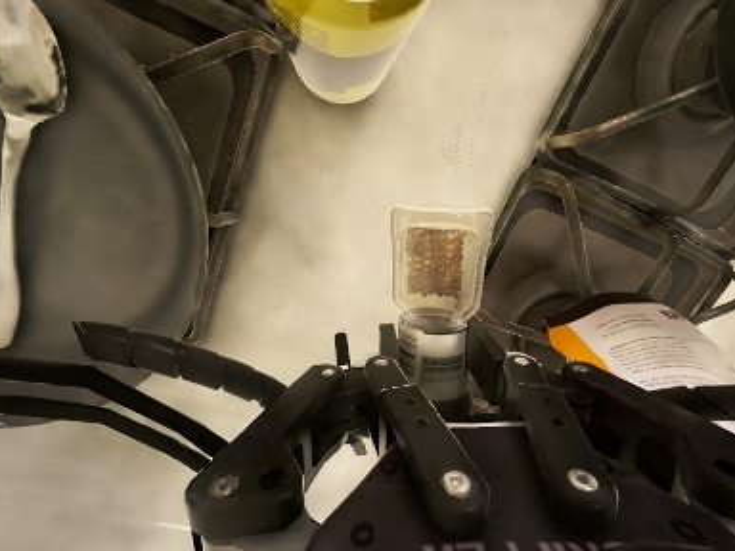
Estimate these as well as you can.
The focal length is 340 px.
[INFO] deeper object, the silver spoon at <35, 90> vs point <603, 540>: The silver spoon at <35, 90>.
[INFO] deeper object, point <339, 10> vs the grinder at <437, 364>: The grinder at <437, 364>.
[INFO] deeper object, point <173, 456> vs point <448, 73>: Point <448, 73>.
